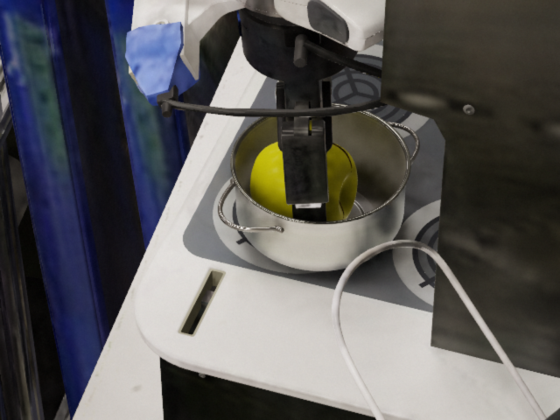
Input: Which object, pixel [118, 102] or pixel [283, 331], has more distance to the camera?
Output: pixel [118, 102]
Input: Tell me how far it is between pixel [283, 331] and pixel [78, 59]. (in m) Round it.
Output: 1.1 m
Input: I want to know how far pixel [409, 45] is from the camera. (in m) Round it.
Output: 1.2 m
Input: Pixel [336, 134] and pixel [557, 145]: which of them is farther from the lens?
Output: pixel [336, 134]
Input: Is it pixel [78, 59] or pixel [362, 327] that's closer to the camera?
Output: pixel [362, 327]
